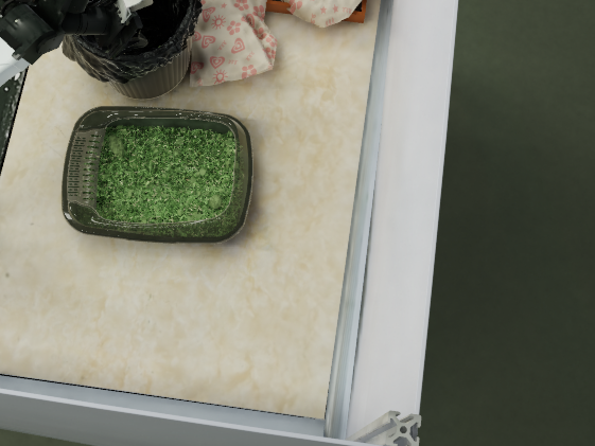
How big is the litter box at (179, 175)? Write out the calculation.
Physical span ≈ 36.5 cm
Edge pixels: (63, 168), (253, 181)
Apparent span = √((253 − 63)² + (181 − 168)²) = 190 px
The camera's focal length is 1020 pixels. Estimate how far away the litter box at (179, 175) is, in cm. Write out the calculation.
Depth = focal length × physical span / apparent span = 1020 × 36.5 / 190 = 195.9 cm
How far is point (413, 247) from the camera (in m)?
1.176
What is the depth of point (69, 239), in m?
1.971
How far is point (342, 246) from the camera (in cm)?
197.5
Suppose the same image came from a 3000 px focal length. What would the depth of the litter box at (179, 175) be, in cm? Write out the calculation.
Depth = focal length × physical span / apparent span = 3000 × 36.5 / 190 = 576.3 cm
